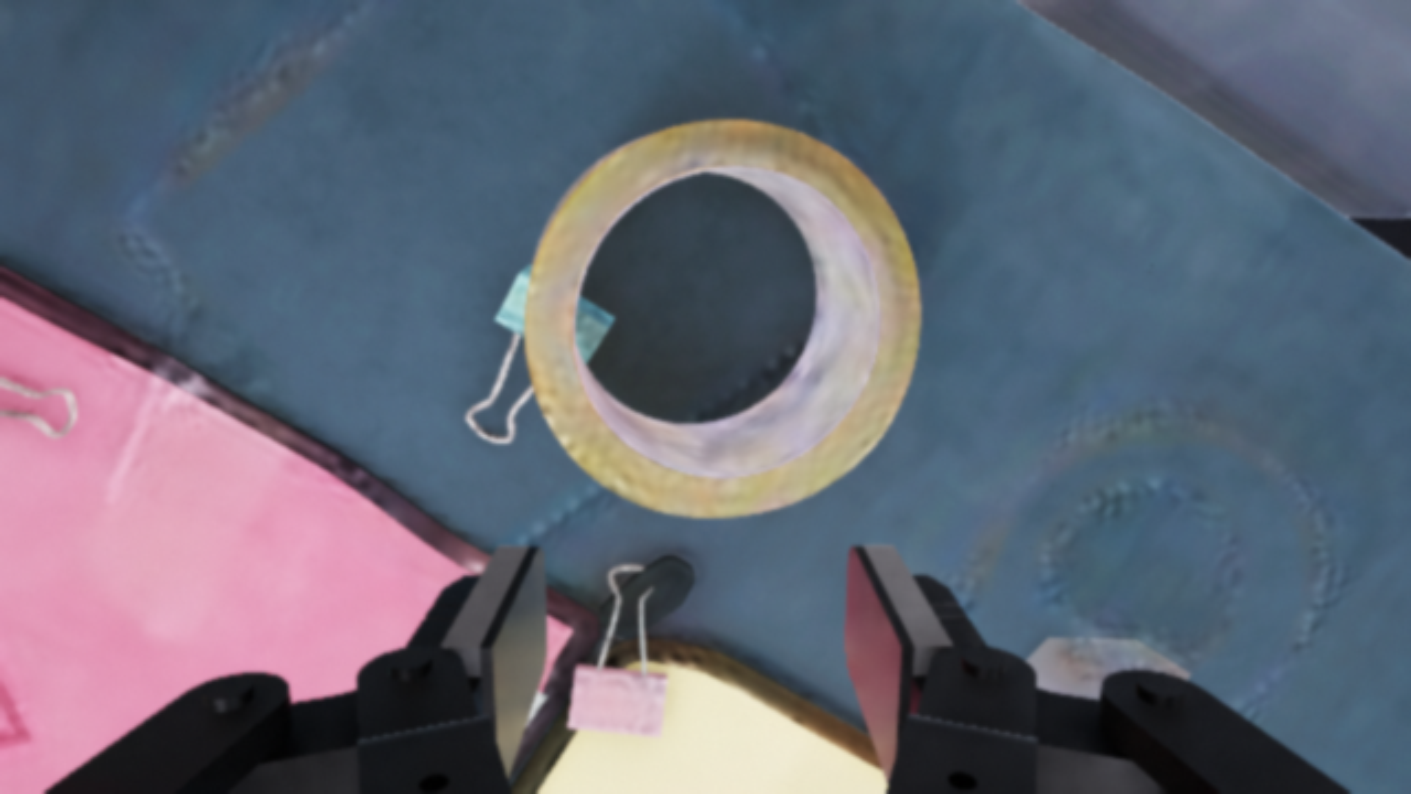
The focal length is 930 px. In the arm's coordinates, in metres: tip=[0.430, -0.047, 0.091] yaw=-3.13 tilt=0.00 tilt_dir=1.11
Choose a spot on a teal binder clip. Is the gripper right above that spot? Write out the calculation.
Teal binder clip: at (514, 305)
Spot straight below the gripper: (696, 398)
Error right in the image ≈ -0.055 m
Error up in the image ≈ 0.031 m
Image right, in the arm's axes = (cos(yaw), sin(yaw)) = (cos(-3.13), sin(-3.13)) = (-1.000, -0.012)
Image up, in the arm's axes = (-sin(yaw), cos(yaw)) = (0.012, -1.000)
Move = error right × image right + error up × image up = -0.055 × (-1.000, -0.012) + 0.031 × (0.012, -1.000) = (0.055, -0.030) m
Target = tip + move = (0.430, -0.047) + (0.055, -0.030) = (0.485, -0.077) m
Distance to move = √(0.055² + (-0.030)²) = 0.063 m
Lined up (within 0.02 m)? 0.063 ≥ 0.02, so no
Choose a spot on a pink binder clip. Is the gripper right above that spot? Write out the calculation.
Pink binder clip: at (638, 713)
Spot straight below the gripper: (696, 398)
Error right in the image ≈ -0.018 m
Error up in the image ≈ -0.104 m
Image right, in the arm's axes = (cos(yaw), sin(yaw)) = (cos(-3.13), sin(-3.13)) = (-1.000, -0.012)
Image up, in the arm's axes = (-sin(yaw), cos(yaw)) = (0.012, -1.000)
Move = error right × image right + error up × image up = -0.018 × (-1.000, -0.012) + (-0.104) × (0.012, -1.000) = (0.017, 0.104) m
Target = tip + move = (0.430, -0.047) + (0.017, 0.104) = (0.447, 0.057) m
Distance to move = √(0.017² + 0.104²) = 0.105 m
Lined up (within 0.02 m)? 0.105 ≥ 0.02, so no
